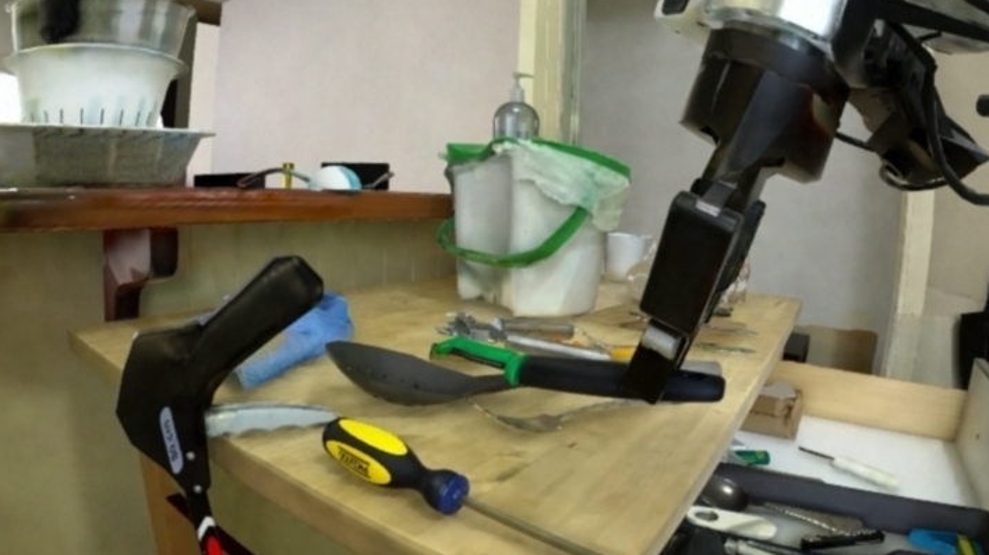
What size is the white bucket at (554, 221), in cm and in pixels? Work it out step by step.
Real size ≈ 23.4 cm
Edge pixels: (531, 316), (534, 136)
Size in the image = √((534 - 531)² + (316 - 136)²) = 180 px
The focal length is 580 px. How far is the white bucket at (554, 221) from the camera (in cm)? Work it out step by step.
Distance = focal length × real size / size in the image = 580 × 23.4 / 180 = 75.4 cm
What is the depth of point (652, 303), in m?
0.234
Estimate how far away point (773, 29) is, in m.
0.207
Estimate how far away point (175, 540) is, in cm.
64.2
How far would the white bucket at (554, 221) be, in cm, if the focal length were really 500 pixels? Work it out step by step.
Distance = focal length × real size / size in the image = 500 × 23.4 / 180 = 65.0 cm
